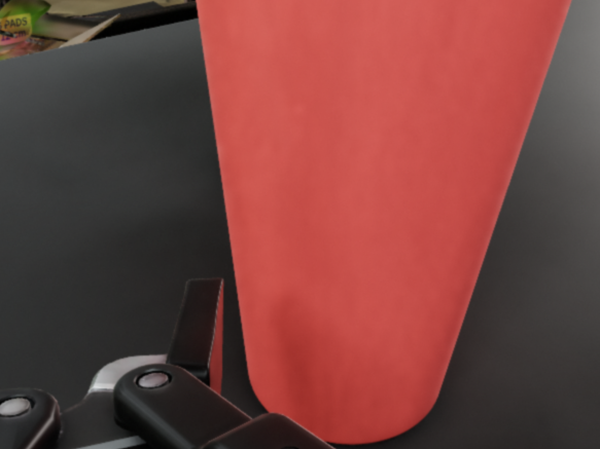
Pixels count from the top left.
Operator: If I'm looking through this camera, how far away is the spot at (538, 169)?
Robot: Around 13.7 in.
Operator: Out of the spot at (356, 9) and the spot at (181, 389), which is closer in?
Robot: The spot at (181, 389).
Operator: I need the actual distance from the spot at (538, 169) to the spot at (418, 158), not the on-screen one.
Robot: Around 8.4 in.
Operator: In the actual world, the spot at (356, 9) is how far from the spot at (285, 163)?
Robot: Around 1.6 in.
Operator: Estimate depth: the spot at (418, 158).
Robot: Around 6.0 in.
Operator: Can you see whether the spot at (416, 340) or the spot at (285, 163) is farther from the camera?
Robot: The spot at (416, 340).
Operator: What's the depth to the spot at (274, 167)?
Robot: Around 6.4 in.
